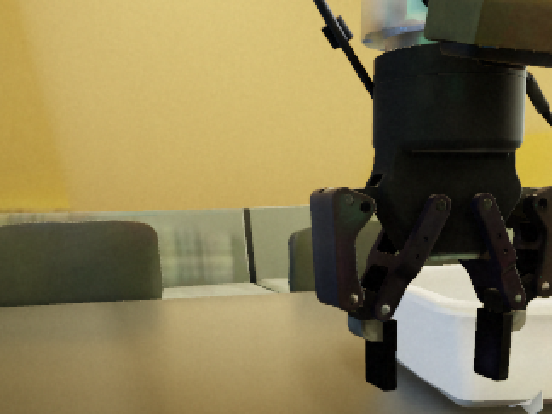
<question>At what distance from the camera does point x=513, y=336 appear? Answer in m. Round it. Number only.</question>
<answer>0.58</answer>
<question>camera to point x=288, y=392 distance pls
Answer in m. Round it. Number only.</question>
<answer>0.64</answer>
<question>Is it point x=402, y=287 or point x=454, y=362 that's closer to the camera?</question>
<answer>point x=402, y=287</answer>
<question>I need to know: is point x=224, y=387 nearer the camera than point x=515, y=189 is?</question>
<answer>no</answer>
<question>Need depth of point x=532, y=31 from the camera. Answer in m. Round it. Number only.</question>
<answer>0.26</answer>
